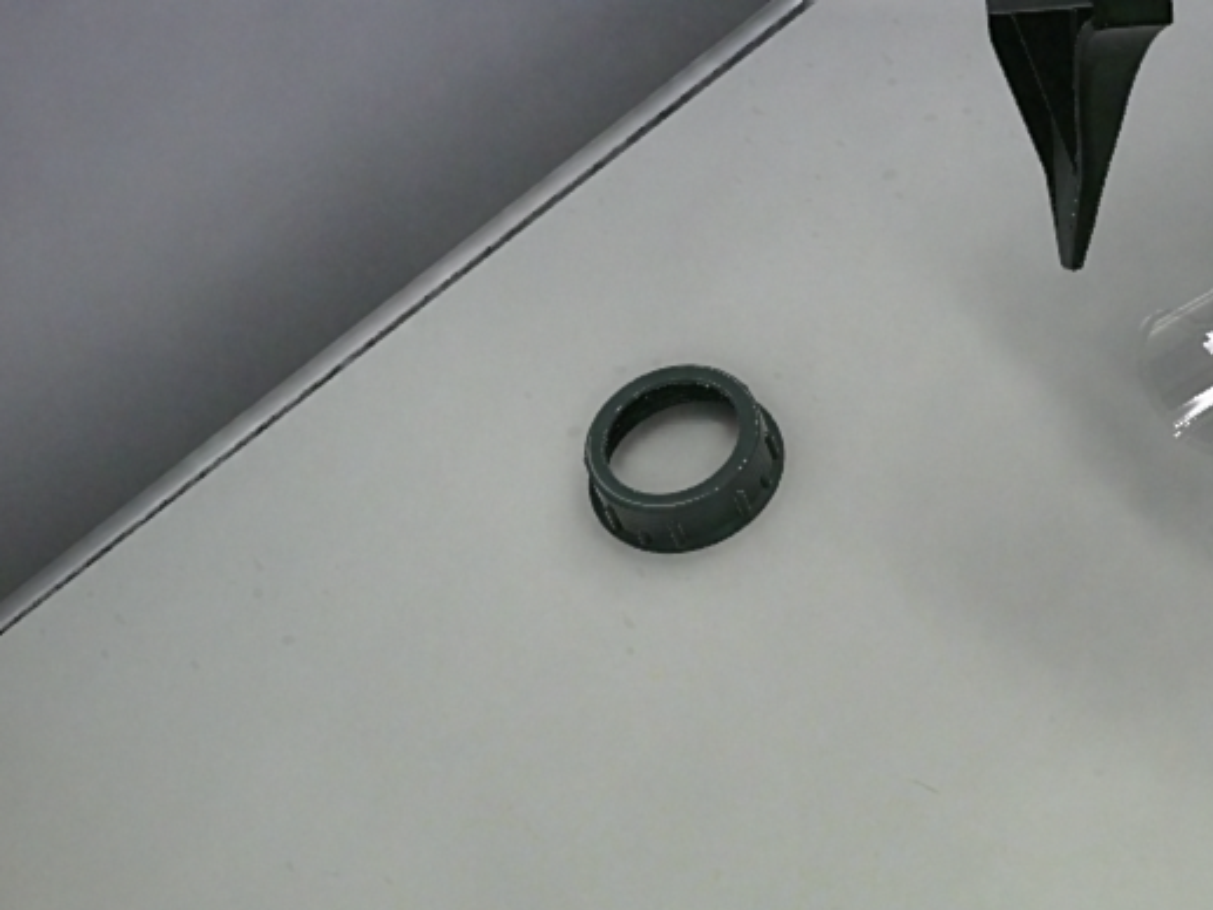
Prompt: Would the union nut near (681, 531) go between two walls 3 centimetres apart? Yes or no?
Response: No.

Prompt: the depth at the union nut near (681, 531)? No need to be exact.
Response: 90 centimetres.

